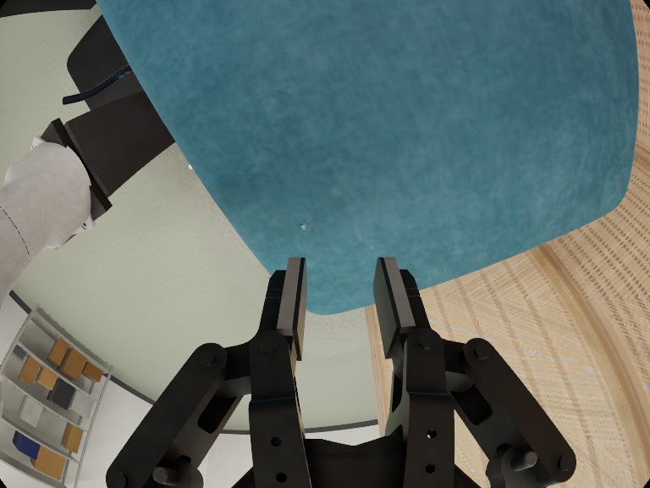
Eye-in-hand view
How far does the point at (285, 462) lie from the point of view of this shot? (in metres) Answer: ~0.047 meters
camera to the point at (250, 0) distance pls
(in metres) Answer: ~0.192 meters
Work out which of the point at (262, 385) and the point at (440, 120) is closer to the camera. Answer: The point at (262, 385)
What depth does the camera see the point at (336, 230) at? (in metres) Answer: ~0.370 meters
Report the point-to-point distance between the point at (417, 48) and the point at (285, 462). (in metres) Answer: ~0.323 meters
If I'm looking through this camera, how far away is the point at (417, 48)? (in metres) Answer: ~0.224 meters
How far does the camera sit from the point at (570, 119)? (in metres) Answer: ~0.248 meters
